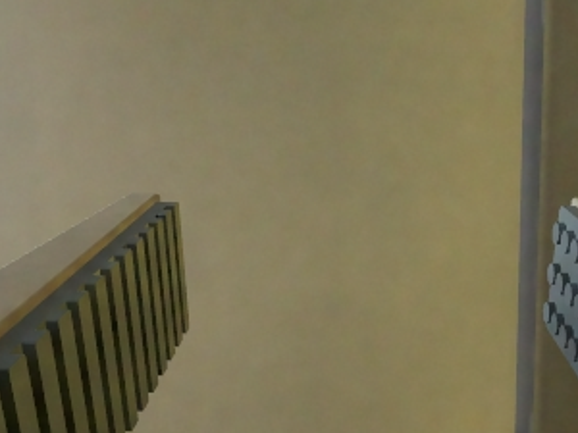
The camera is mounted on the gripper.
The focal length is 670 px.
Prompt: Is it more than 40 cm from the camera to pixel (251,151)? Reply YES or NO.
Response: NO.

Prompt: camera to pixel (341,187) distance pls
Report lengths in centimetres. Leave out the unit.
Response: 20.2

Prompt: I'd like the distance from the camera to pixel (262,343). Report lengths in centimetres. Leave out the unit.
Response: 20.4

Prompt: Quick sanity check: pixel (390,60) more than 30 cm out from the camera? Reply YES or NO.
Response: NO.

Prompt: What distance separates pixel (262,241) from the camera? Report lengths in centimetres. Leave out the unit.
Response: 20.4

Prompt: Measure pixel (341,187) to pixel (262,343), straight line. Report lengths in centimetres. Leave out the unit.
Response: 5.3

Prompt: How far do you reckon pixel (390,60) is from pixel (262,241)? Report lengths in centimetres. Leave out the unit.
Response: 6.6

Prompt: Distance of pixel (409,243) relative to pixel (253,72)? Report lengths in centimetres. Leave out the unit.
Response: 6.9

